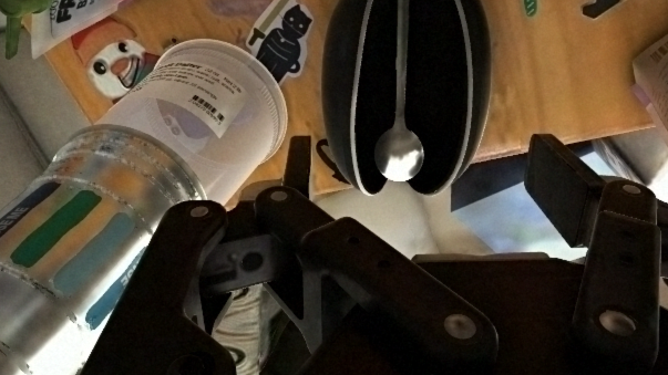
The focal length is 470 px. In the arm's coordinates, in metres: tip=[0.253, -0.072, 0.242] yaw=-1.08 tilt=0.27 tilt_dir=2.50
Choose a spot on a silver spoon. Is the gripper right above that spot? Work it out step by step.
Silver spoon: pixel (397, 152)
Where the gripper would land: (431, 21)
Error right in the picture ≈ -0.013 m
Error up in the picture ≈ -0.084 m
Picture right, in the arm's axes = (cos(yaw), sin(yaw)) = (cos(-1.08), sin(-1.08)) = (0.471, -0.882)
Picture up, in the arm's axes = (-sin(yaw), cos(yaw)) = (0.882, 0.471)
Move = error right × picture right + error up × picture up = -0.013 × (0.471, -0.882) + (-0.084) × (0.882, 0.471) = (-0.080, -0.028) m
New position = tip + move = (0.253, -0.072) + (-0.080, -0.028) = (0.173, -0.100) m
Length of the move = √((-0.080)² + (-0.028)²) = 0.085 m
Lined up (within 0.02 m)? 0.085 ≥ 0.02, so no
